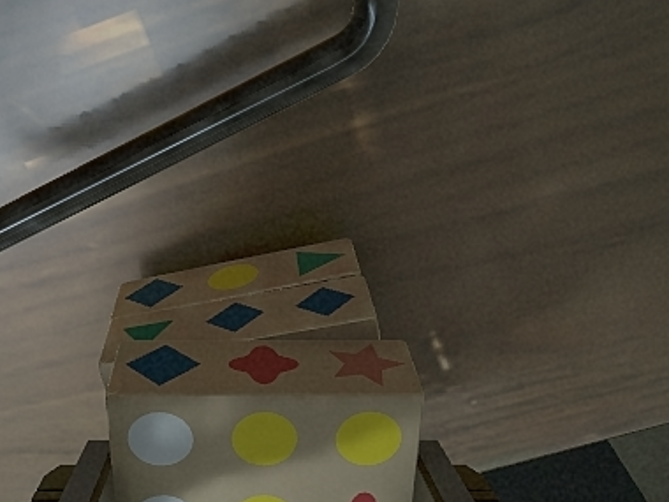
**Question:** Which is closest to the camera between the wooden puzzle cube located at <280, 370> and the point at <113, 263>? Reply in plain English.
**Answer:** I'd say the wooden puzzle cube located at <280, 370>.

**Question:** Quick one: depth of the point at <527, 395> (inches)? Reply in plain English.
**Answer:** It's roughly 9.0 inches from the lens.

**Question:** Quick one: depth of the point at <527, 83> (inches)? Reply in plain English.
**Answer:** Estimated at 7.6 inches.

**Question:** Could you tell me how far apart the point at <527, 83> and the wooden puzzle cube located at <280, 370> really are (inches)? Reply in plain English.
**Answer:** I'd say 3.6 inches.

